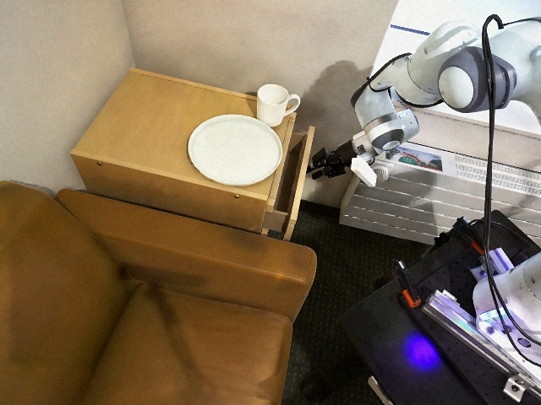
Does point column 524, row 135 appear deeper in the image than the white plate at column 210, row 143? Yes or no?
yes
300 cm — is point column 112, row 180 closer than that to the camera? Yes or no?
yes
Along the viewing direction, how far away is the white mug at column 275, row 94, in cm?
111.7
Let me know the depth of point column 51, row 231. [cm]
79.5
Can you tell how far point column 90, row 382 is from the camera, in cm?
94.2
